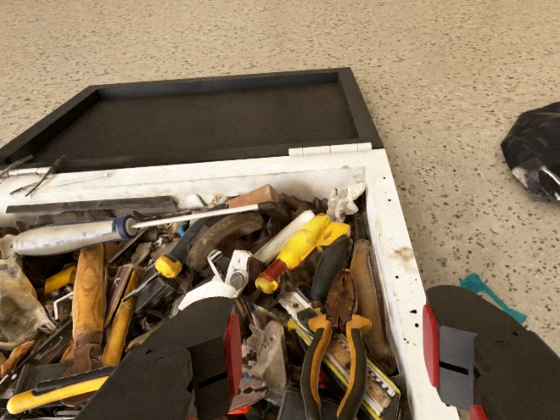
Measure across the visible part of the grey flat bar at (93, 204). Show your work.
True size ~ 17.6 cm
Endpoints: (5, 210), (173, 200)
Size in pixels = sqrt((173 - 5)**2 + (210 - 200)**2) = 168 px
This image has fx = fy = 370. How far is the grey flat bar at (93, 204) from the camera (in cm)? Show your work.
Distance = focal length * true size / size in pixels = 370 * 17.6 / 168 = 38.8 cm
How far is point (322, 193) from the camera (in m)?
0.421
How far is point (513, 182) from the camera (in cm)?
49.3
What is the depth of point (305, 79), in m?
0.652
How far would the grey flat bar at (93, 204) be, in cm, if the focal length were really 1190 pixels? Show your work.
Distance = focal length * true size / size in pixels = 1190 * 17.6 / 168 = 124.7 cm
